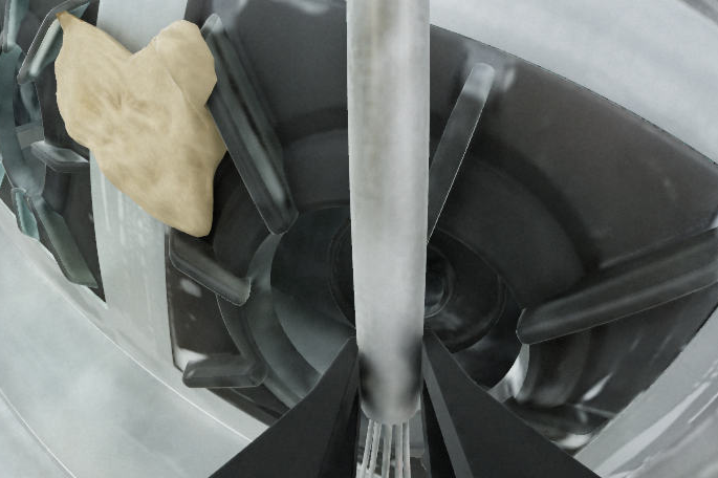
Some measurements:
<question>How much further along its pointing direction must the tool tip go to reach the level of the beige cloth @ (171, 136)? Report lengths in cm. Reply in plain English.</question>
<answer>Counting only the direction the gripper points, the beige cloth @ (171, 136) is ahead of the jaw tips by 8.5 centimeters.</answer>
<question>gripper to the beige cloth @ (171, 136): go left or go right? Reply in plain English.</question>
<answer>In the photo, the beige cloth @ (171, 136) is found to the left of the gripper.</answer>
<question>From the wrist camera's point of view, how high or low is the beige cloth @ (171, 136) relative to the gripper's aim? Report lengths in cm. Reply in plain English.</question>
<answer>The gripper's vertical error to the beige cloth @ (171, 136), expressed in its own frame, is 4.7 centimeters up.</answer>
